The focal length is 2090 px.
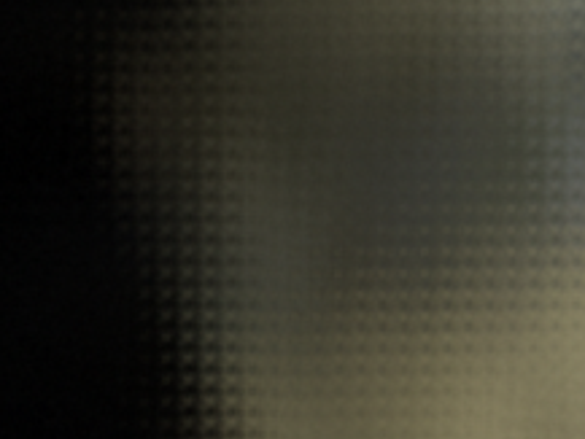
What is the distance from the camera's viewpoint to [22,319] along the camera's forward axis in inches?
16.58

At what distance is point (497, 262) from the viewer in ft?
1.585

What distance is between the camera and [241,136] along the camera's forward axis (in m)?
0.426

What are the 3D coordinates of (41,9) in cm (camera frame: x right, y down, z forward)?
(-4.7, -3.9, 38.7)

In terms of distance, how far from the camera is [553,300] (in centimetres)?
50.0

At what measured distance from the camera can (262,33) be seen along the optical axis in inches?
16.38

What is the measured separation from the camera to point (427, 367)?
489mm

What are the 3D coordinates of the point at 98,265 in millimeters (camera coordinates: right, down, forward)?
(-39, 9, 424)

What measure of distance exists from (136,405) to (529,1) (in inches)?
4.77

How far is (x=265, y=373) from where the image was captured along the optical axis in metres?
0.463

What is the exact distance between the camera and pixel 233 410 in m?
0.463

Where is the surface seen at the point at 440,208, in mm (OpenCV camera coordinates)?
(33, -2, 465)

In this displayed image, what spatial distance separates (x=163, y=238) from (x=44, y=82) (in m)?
0.049

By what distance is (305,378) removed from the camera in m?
0.470
